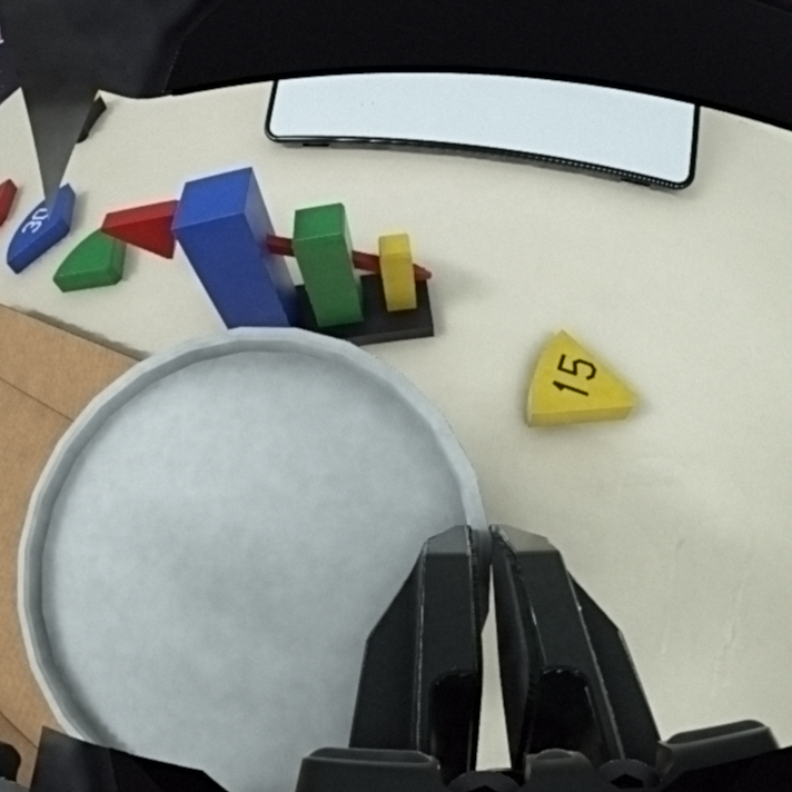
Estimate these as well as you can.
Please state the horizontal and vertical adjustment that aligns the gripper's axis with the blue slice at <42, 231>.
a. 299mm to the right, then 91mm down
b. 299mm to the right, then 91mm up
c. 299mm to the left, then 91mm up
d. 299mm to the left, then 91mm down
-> c
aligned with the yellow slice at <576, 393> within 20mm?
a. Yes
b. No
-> b
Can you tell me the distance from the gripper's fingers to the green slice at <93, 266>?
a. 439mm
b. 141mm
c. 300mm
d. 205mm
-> c
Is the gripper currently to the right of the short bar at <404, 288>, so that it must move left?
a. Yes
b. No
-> a
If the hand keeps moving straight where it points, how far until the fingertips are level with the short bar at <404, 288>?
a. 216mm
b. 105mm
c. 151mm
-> c
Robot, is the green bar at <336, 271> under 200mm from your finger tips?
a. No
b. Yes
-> b
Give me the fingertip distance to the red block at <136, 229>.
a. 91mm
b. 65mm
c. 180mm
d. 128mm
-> c
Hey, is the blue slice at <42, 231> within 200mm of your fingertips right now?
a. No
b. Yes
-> a
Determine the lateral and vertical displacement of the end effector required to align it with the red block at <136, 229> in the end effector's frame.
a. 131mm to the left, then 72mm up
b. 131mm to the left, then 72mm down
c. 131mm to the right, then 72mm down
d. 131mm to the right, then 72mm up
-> a
